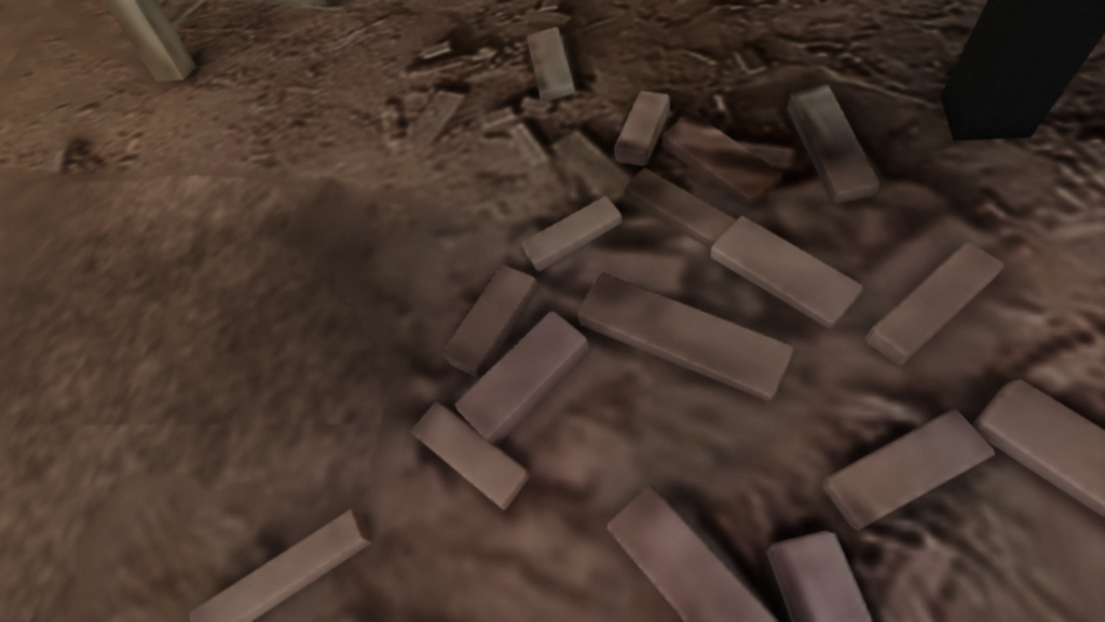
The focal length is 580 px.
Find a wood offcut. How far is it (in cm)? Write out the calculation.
Location: (799, 568)
Endpoints: (783, 597), (852, 571)
Size in pixels = sqrt((852 - 783)^2 + (597 - 571)^2) = 74 px
Physical size: about 3.2 cm
Depth = focal length * physical size / size in pixels = 580 * 3.2 / 74 = 25.1 cm
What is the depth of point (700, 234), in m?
0.36
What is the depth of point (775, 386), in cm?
30.3
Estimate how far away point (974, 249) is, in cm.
30.9
